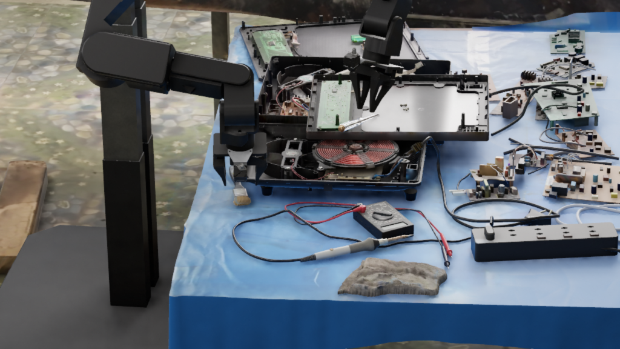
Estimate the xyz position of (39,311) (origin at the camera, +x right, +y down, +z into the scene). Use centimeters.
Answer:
(-58.9, 29.7, 494.5)

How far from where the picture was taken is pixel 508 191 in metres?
4.498

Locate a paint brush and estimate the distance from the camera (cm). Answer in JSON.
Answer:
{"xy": [238, 191], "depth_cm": 450.5}

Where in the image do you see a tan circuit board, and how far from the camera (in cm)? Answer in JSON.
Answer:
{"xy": [592, 175], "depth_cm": 455.9}

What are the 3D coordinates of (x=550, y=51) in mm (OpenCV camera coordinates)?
(545, -280, 5169)

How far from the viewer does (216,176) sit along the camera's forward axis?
15.055ft

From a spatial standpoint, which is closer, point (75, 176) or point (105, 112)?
point (105, 112)

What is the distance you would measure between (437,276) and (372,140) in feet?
1.712

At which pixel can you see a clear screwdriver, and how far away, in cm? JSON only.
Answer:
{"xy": [347, 126], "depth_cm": 456.9}

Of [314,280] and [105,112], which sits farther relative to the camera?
[105,112]

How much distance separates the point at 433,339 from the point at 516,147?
0.639 m

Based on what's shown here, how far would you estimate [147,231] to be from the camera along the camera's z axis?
4924mm

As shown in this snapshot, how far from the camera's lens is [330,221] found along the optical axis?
14.439 feet

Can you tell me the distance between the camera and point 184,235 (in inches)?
171.32

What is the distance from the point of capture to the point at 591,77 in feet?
16.463

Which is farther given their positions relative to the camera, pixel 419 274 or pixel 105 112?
pixel 105 112

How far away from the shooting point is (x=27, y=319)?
4914 millimetres

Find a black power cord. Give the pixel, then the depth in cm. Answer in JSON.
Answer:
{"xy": [531, 218], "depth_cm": 430.8}

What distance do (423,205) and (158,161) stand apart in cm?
189.1

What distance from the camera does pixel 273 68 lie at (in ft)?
16.386

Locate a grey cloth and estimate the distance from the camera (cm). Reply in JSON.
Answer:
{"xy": [390, 276], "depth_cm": 414.4}

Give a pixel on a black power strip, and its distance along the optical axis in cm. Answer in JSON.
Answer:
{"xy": [491, 241], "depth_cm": 423.0}

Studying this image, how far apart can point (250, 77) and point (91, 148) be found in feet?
6.798
